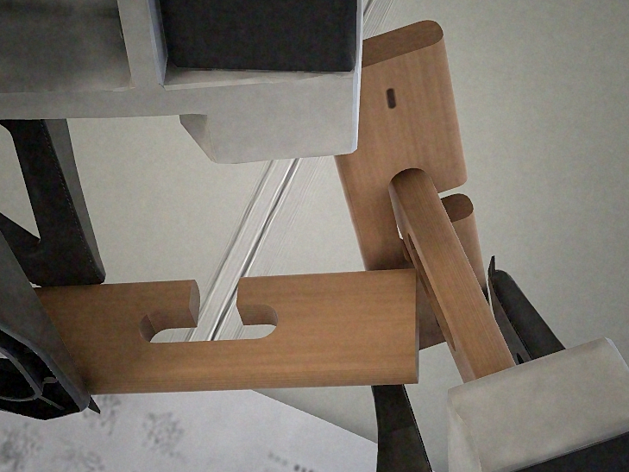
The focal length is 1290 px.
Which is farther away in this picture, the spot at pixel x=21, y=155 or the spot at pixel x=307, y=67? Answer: the spot at pixel x=21, y=155
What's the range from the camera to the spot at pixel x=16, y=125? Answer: approx. 26.2 cm
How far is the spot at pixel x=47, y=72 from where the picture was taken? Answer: approx. 19.9 cm
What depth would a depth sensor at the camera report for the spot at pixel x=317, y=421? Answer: approx. 55.4 cm
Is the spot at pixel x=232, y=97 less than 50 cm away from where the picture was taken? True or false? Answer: true
